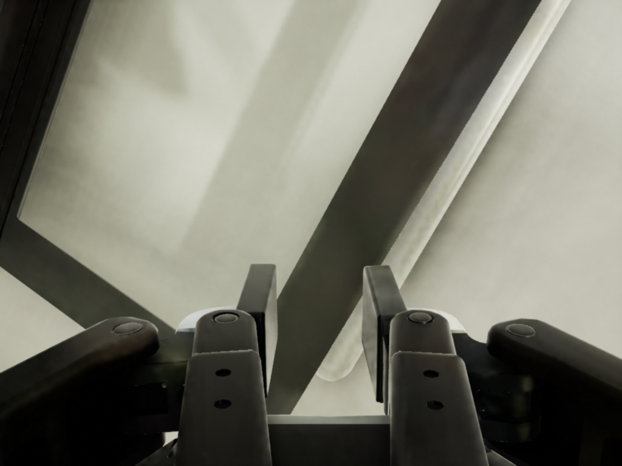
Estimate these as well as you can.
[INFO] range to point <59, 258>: 0.268 m
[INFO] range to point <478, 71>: 0.195 m
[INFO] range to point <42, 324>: 0.327 m
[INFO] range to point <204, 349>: 0.111 m
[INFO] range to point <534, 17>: 0.213 m
